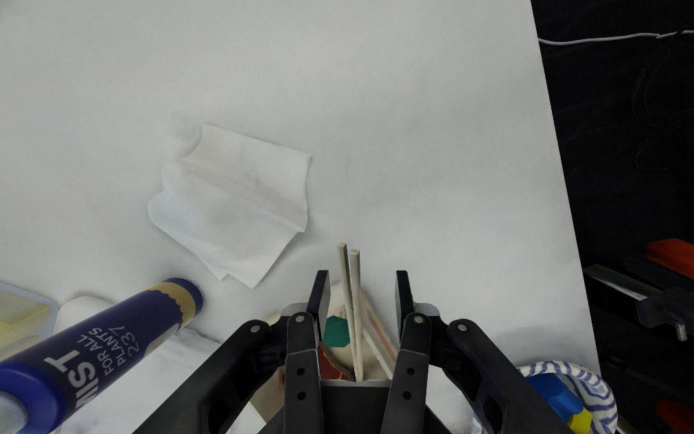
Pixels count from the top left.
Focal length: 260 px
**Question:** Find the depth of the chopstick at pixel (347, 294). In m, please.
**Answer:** 0.190 m.

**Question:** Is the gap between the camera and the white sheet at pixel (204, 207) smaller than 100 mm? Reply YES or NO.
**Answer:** NO.

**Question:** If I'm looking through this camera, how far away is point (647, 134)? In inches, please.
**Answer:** 34.6 in.

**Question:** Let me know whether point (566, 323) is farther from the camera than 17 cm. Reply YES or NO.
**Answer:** YES.

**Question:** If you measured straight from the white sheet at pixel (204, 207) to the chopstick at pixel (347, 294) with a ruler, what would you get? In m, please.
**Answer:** 0.131 m.

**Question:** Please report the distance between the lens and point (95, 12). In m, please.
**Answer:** 0.265 m.

